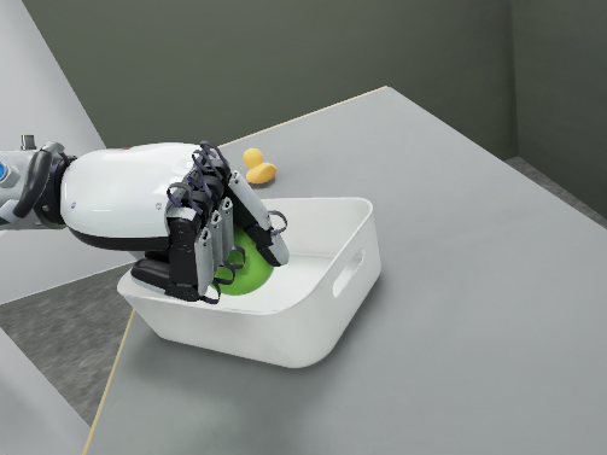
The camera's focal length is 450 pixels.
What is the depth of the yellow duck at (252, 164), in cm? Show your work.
Real span ≈ 7.3 cm
Edge pixels: (243, 155), (267, 181)
Span in pixels = √((267 − 243)² + (181 − 155)²) = 35 px
Depth = focal length × real span / span in pixels = 450 × 7.3 / 35 = 93.9 cm
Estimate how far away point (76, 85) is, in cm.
196.7
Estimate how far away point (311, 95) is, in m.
2.083
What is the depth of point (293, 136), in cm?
115.3
